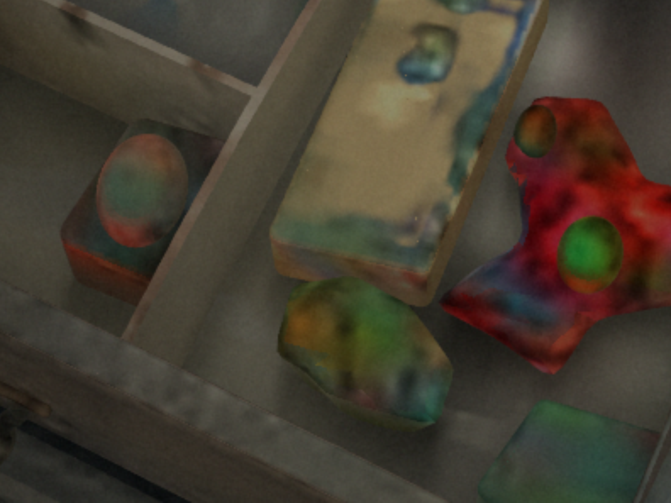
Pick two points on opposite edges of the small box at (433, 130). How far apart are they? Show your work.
Actual size ≈ 2.9 cm
Endpoints: (332, 89), (492, 155)
Size in pixels = √((492 − 332)² + (155 − 89)²) = 173 px
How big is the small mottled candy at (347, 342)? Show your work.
Actual size ≈ 2.9 cm
Endpoints: (284, 308), (445, 396)
Size in pixels = √((445 − 284)² + (396 − 308)²) = 183 px
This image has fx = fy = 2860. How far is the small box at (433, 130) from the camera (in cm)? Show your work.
Depth = focal length × actual size / size in pixels = 2860 × 2.9 / 173 = 47.9 cm
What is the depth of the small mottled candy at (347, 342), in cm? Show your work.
Depth = focal length × actual size / size in pixels = 2860 × 2.9 / 183 = 45.3 cm
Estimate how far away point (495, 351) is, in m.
0.475
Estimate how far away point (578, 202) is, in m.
0.469
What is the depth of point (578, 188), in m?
0.471
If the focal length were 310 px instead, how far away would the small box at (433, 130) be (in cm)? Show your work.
Depth = focal length × actual size / size in pixels = 310 × 2.9 / 173 = 5.2 cm
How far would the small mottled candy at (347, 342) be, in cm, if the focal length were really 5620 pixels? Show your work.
Depth = focal length × actual size / size in pixels = 5620 × 2.9 / 183 = 89.1 cm
